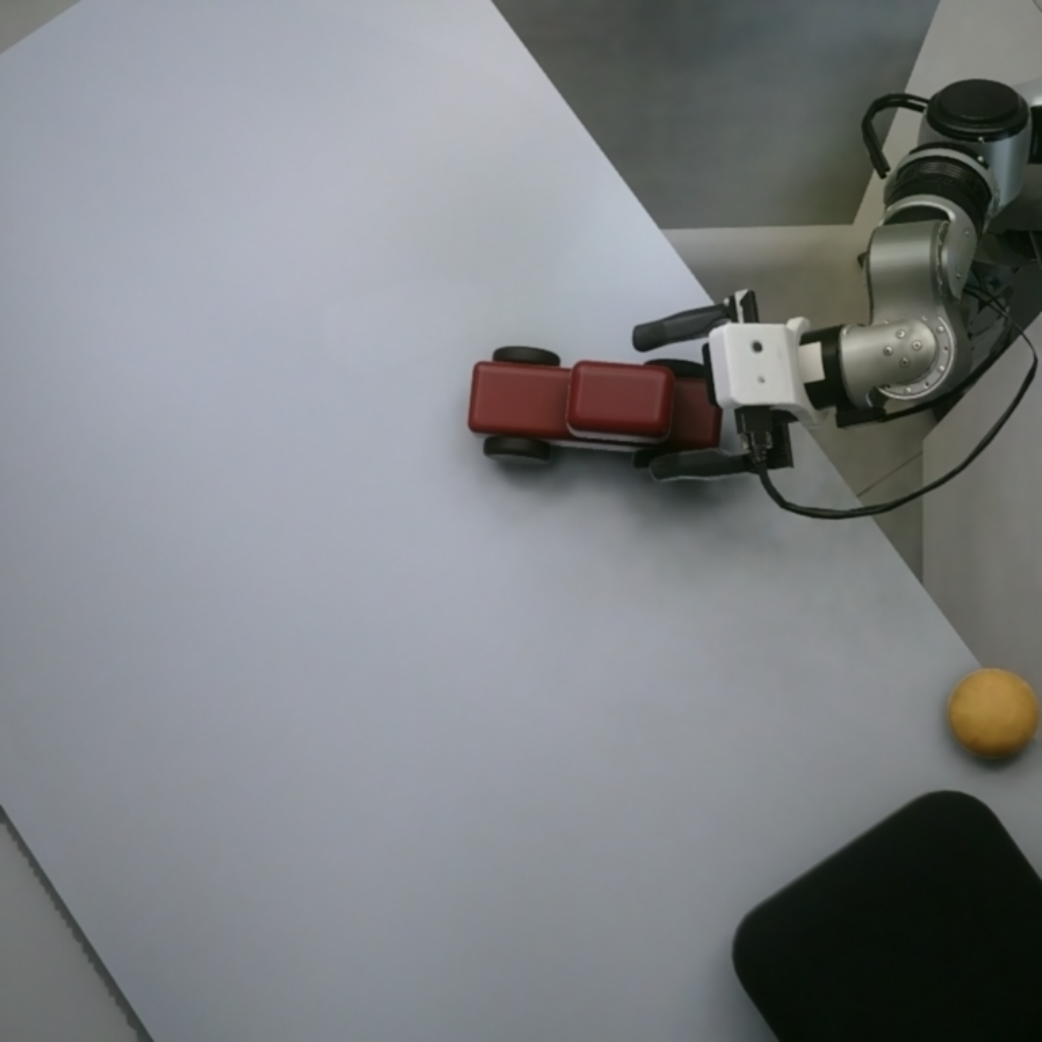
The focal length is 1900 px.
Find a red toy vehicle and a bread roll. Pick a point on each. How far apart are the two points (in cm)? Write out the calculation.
Red toy vehicle: pixel (594, 407), depth: about 119.1 cm
Bread roll: pixel (988, 729), depth: about 120.9 cm
Offset in the image plane: about 32.3 cm
Depth offset = 120.9 - 119.1 = 1.8 cm
Total distance = sqrt(offset in the image plane^2 + depth offset^2) = sqrt(32.3^2 + 1.8^2) = 32.4 cm
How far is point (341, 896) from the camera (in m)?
1.253
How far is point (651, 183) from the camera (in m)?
2.102
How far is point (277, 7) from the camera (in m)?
1.328
